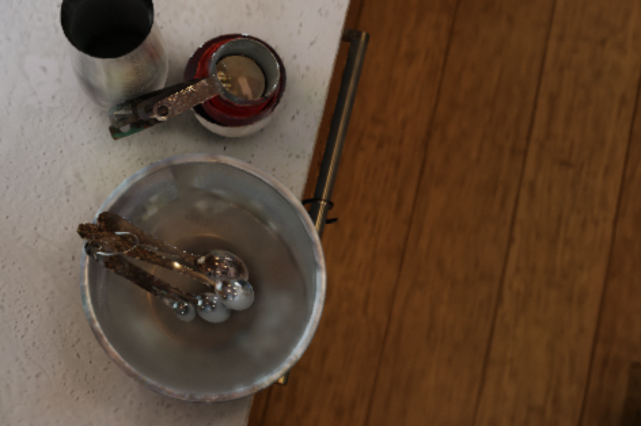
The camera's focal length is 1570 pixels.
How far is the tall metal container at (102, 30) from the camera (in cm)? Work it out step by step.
True span ≈ 7.7 cm
Opposite edges: (69, 51), (157, 22)
Apparent span = √((157 - 69)² + (51 - 22)²) = 93 px
Distance from the camera = focal length · true span / apparent span = 1570 · 7.7 / 93 = 130.0 cm
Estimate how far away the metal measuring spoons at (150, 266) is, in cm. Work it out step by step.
True span ≈ 15.1 cm
Opposite edges: (85, 245), (252, 301)
Apparent span = √((252 - 85)² + (301 - 245)²) = 176 px
Distance from the camera = focal length · true span / apparent span = 1570 · 15.1 / 176 = 134.7 cm
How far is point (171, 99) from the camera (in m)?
1.301
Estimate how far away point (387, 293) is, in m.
2.200
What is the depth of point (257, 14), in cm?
139.6
